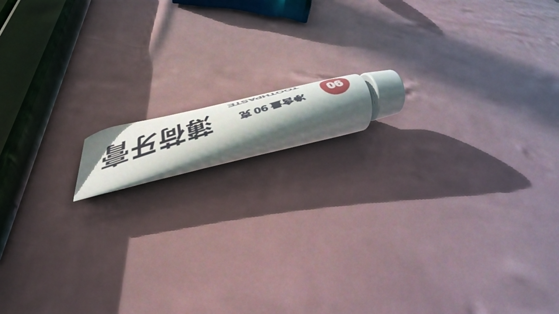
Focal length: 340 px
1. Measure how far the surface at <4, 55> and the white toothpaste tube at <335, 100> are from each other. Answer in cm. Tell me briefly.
Roughly 17.8 centimetres in a straight line.
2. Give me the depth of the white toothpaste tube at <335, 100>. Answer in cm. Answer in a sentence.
I'd estimate 18.1 centimetres.
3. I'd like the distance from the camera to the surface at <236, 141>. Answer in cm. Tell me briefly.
16.9 centimetres or so.
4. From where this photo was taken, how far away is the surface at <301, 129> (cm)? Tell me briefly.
Somewhere near 17.7 centimetres.
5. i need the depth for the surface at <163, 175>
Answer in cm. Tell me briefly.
Depth: 16.0 centimetres.
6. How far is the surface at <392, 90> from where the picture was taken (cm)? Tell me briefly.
Roughly 18.8 centimetres from the viewpoint.
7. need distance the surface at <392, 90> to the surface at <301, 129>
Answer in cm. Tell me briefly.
Close to 5.7 centimetres.
